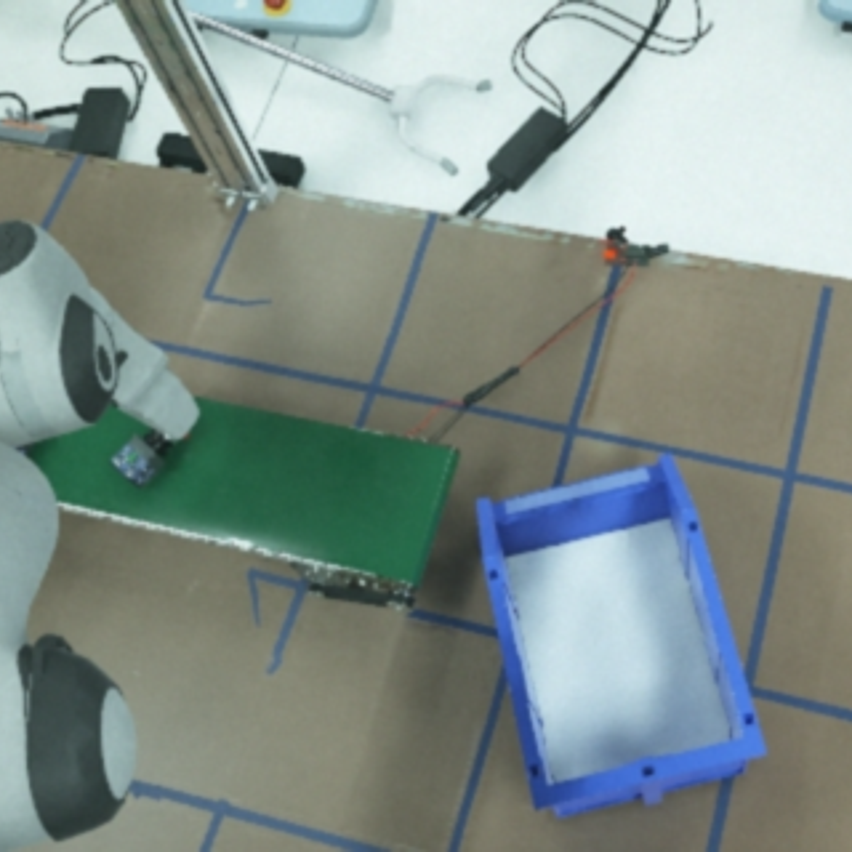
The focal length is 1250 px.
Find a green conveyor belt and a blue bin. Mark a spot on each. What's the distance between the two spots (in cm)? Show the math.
Green conveyor belt: at (280, 475), depth ≈ 132.7 cm
Blue bin: at (512, 533), depth ≈ 129.1 cm
Gap in the image plane ≈ 25.3 cm
Depth gap = 132.7 - 129.1 = 3.6 cm
Straight-line distance = √(gap in the image plane² + depth gap²) = √(25.3² + 3.6²) = 25.6 cm
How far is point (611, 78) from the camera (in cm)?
169.3
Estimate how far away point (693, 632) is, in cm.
125.3
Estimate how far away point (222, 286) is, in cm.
152.2
